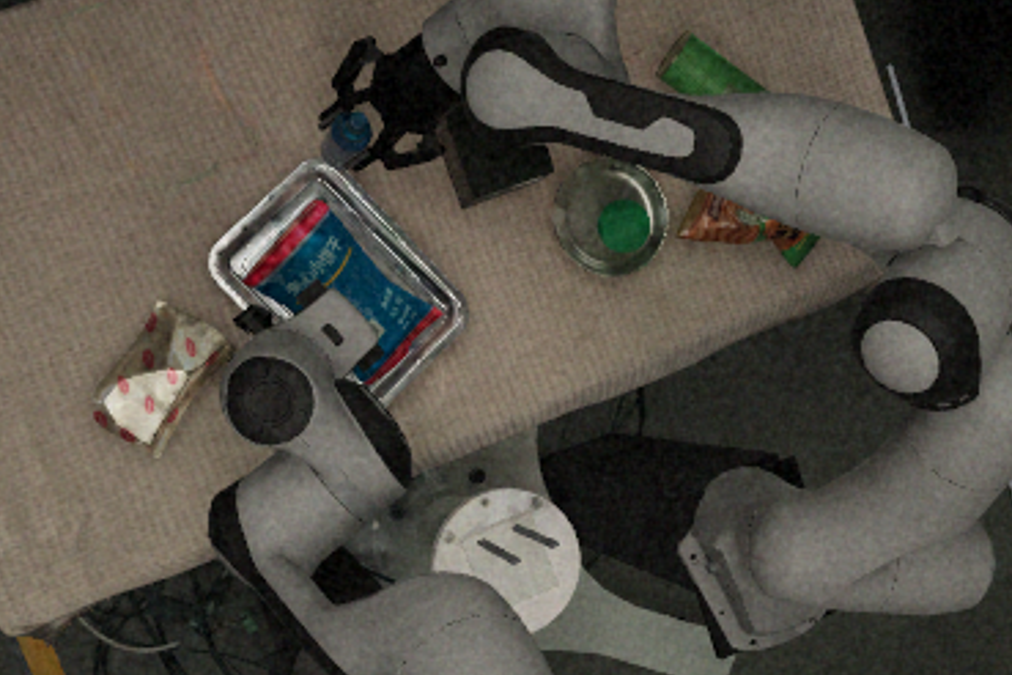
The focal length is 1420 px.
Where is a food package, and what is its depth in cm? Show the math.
Position in the image: (171, 347)
Edge pixels: (117, 435), (200, 321)
Apparent span = √((200 − 117)² + (435 − 321)²) = 141 px
Real span ≈ 15.0 cm
Depth = focal length × real span ÷ apparent span = 1420 × 15.0 ÷ 141 = 151.1 cm
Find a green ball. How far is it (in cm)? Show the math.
Position in the image: (623, 218)
Edge pixels: (623, 200), (623, 252)
Apparent span = 252 − 200 = 52 px
Real span ≈ 5.9 cm
Depth = focal length × real span ÷ apparent span = 1420 × 5.9 ÷ 52 = 161.1 cm
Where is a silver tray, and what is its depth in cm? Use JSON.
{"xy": [226, 253], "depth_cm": 153.9}
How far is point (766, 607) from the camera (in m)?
1.657
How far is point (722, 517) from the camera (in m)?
1.656
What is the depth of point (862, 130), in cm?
113.6
